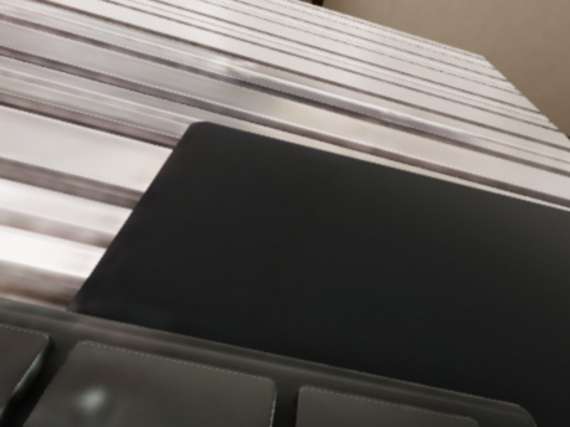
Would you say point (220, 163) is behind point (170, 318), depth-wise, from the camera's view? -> Yes
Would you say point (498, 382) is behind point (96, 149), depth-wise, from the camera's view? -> No
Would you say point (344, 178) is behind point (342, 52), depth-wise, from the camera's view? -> No
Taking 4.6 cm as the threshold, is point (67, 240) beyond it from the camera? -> Yes
